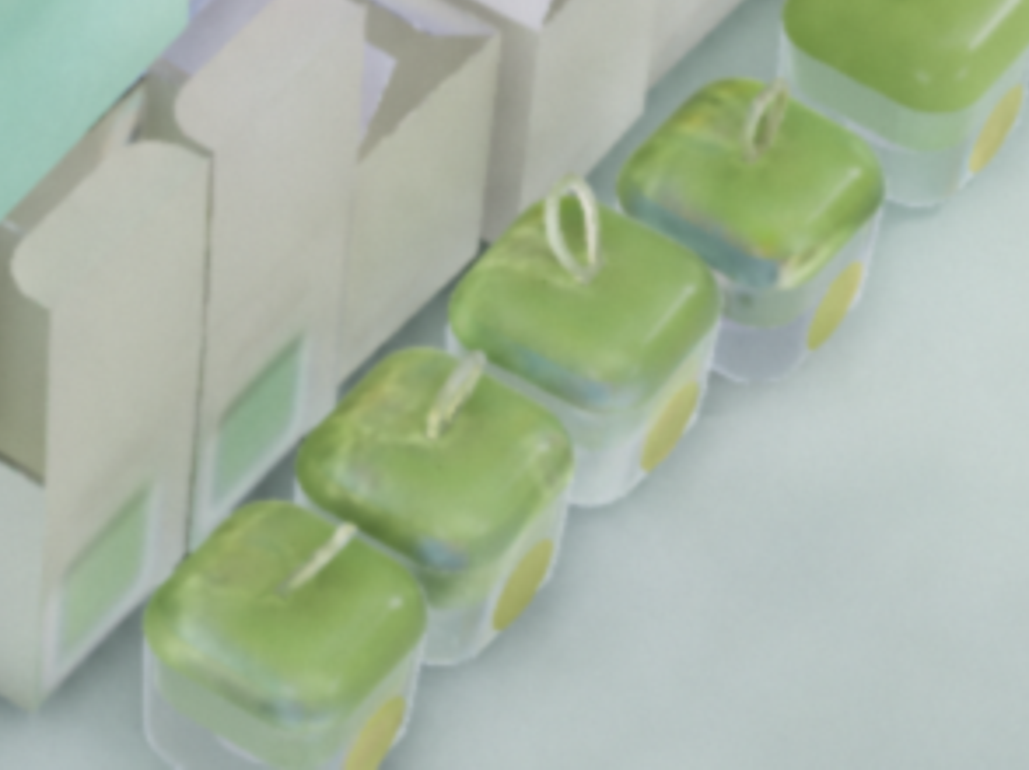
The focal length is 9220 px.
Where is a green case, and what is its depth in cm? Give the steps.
Position in the image: (747, 208)
Opposite edges: (667, 119), (842, 248)
Apparent size = √((842 − 667)² + (248 − 119)²) = 217 px
Real size ≈ 4.4 cm
Distance = focal length × real size / apparent size = 9220 × 4.4 / 217 = 186.9 cm
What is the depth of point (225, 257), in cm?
176.7
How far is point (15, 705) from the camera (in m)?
1.790
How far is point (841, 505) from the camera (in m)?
1.836
